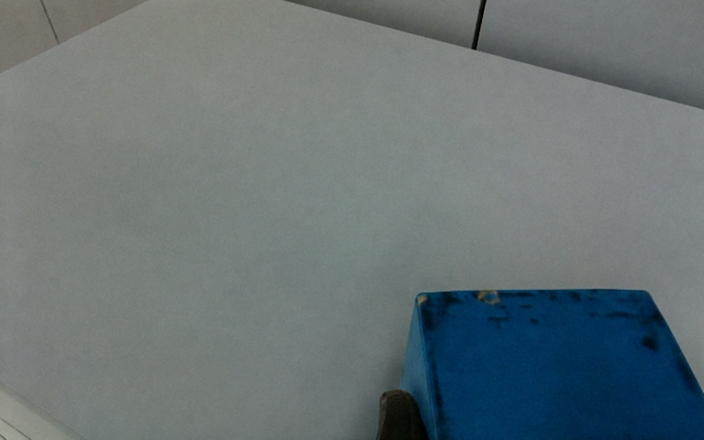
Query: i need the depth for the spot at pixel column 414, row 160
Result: Approximately 22.4 centimetres.
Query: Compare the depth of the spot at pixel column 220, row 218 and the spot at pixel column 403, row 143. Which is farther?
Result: The spot at pixel column 403, row 143.
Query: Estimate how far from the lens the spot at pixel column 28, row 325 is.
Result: Approximately 16.2 centimetres.
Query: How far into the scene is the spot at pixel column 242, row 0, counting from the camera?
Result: Approximately 33.5 centimetres.
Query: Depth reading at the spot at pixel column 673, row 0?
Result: Approximately 25.7 centimetres.
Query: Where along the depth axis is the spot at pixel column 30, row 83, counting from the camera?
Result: Approximately 25.9 centimetres.
